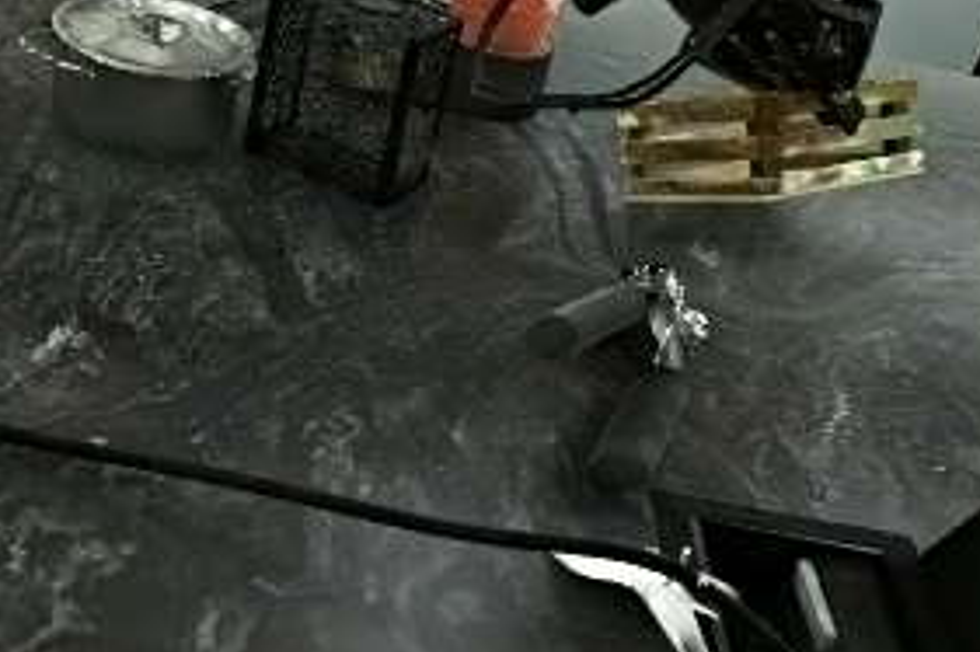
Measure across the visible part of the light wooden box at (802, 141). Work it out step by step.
True size: about 18.7 cm
Edge pixels: (621, 157), (920, 132)
Size in pixels = sqrt((920 - 621)^2 + (157 - 132)^2) = 300 px
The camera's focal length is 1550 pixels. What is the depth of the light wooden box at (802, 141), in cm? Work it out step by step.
Depth = focal length * true size / size in pixels = 1550 * 18.7 / 300 = 96.6 cm
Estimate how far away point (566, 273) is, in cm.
89.1
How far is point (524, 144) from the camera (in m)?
1.05
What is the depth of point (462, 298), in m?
0.84
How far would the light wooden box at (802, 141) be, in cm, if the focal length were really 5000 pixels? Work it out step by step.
Depth = focal length * true size / size in pixels = 5000 * 18.7 / 300 = 311.7 cm
